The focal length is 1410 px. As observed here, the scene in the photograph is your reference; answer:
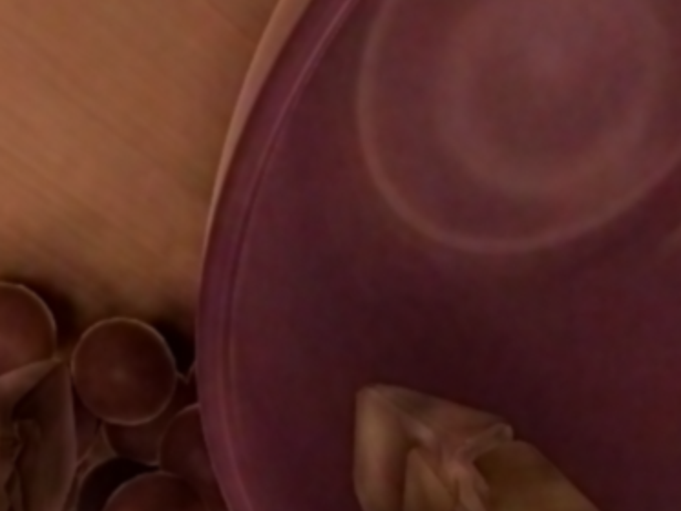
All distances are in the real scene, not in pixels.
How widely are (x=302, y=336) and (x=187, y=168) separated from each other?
0.121ft

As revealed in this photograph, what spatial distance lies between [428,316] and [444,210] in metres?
0.019

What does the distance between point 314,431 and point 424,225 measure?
1.96 inches

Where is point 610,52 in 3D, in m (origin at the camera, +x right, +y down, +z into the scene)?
(0.046, -0.034, 0.241)

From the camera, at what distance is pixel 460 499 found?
0.136 meters

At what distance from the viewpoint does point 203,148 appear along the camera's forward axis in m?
0.233

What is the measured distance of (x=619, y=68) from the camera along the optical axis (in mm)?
243

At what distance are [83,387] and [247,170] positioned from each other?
0.087 meters

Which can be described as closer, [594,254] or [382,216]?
[382,216]

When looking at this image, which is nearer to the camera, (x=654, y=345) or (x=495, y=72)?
(x=495, y=72)

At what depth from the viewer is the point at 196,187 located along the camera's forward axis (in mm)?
236

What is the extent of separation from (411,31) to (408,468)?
0.096 m

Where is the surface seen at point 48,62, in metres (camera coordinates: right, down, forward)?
(-0.045, -0.030, 0.215)

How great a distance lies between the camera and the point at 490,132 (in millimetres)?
241

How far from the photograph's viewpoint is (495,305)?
0.845 ft

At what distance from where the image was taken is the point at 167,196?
23.5cm

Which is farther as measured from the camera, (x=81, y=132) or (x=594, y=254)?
(x=594, y=254)

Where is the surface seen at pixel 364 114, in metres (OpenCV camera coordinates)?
(0.004, -0.023, 0.230)

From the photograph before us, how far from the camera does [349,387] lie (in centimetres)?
22.8

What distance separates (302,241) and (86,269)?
1.55 inches

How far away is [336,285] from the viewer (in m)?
0.234
